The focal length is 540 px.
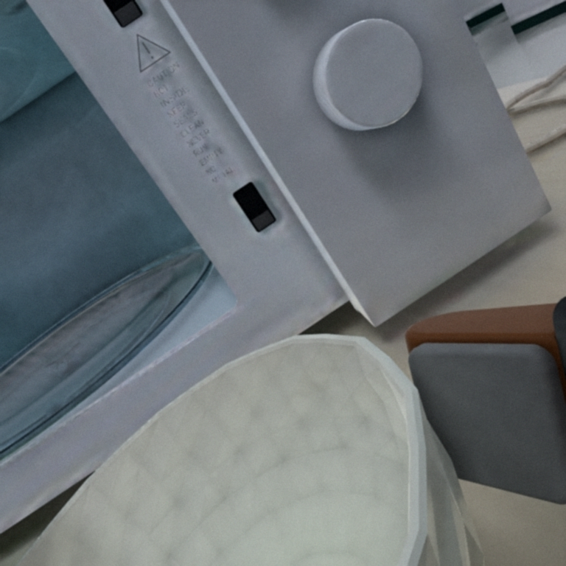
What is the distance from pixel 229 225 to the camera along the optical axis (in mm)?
251

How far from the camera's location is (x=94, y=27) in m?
0.22

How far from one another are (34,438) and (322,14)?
9.23 inches

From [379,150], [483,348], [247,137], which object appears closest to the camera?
[483,348]

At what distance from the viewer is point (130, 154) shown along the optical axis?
18.50 inches

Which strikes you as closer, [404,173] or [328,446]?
[328,446]

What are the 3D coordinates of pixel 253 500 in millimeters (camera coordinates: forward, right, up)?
(131, -7, -53)

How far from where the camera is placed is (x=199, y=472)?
0.14 metres

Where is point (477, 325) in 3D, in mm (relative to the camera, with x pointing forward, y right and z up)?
(86, 31, -7)

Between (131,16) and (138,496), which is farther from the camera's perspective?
(131,16)

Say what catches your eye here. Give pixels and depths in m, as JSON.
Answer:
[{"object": "microwave power cord", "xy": [516, 109], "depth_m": 0.419}, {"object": "glass turntable plate", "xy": [117, 340], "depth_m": 0.302}]

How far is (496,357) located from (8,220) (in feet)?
1.61

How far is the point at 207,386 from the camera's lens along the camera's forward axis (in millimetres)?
131

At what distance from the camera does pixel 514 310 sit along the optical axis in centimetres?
9.0

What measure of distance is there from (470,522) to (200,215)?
0.20 metres

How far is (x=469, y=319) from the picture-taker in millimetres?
92

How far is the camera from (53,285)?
19.51 inches

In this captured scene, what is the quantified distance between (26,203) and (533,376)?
48.7cm
